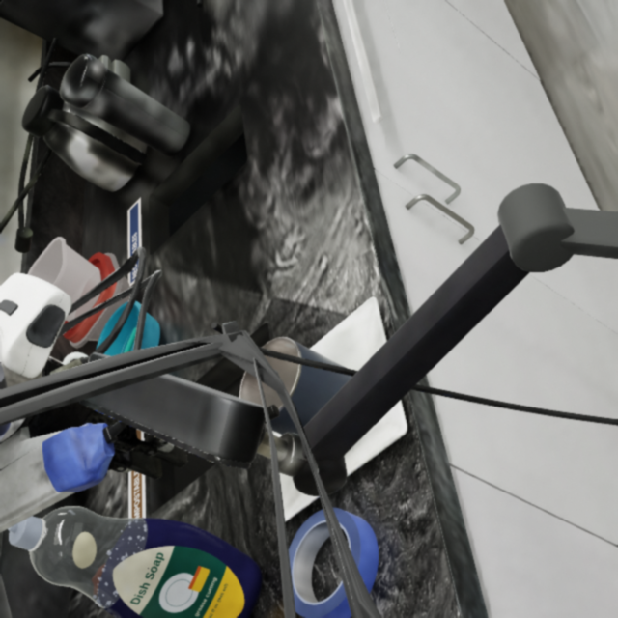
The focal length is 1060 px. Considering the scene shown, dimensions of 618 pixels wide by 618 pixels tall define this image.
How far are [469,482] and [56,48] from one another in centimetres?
146.6

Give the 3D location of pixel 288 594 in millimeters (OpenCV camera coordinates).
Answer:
(-5, 68, 253)

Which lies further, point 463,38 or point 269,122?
point 463,38

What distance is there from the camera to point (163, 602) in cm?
102.4

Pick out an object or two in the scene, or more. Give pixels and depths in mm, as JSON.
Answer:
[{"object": "cabinet door", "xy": [487, 14], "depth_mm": 2300}]

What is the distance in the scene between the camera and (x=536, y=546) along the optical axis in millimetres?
1060

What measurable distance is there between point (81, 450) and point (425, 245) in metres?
0.691

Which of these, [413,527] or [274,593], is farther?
[274,593]

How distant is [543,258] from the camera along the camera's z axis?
1.821 feet

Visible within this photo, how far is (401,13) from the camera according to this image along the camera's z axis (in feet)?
6.055

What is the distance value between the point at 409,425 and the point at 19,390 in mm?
717

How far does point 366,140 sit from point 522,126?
71.1 centimetres

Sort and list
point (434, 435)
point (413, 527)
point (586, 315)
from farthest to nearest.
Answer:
1. point (586, 315)
2. point (434, 435)
3. point (413, 527)

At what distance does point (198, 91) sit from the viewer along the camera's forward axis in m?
1.725

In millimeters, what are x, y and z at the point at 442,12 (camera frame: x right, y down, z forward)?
(259, -575, 2053)

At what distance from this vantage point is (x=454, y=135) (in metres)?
1.646

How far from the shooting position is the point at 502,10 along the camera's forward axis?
2442mm

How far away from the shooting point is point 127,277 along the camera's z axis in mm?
1635
